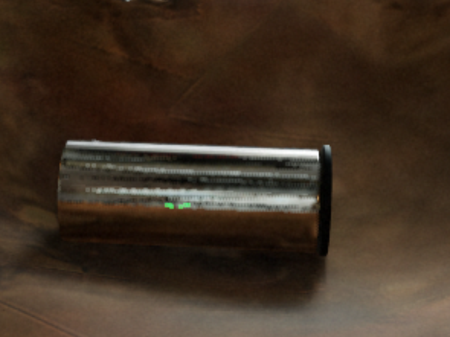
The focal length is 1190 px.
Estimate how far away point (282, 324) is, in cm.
30.8
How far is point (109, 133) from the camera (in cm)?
41.1
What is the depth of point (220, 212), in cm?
35.0
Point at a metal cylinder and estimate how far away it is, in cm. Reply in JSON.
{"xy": [159, 202], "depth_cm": 35.1}
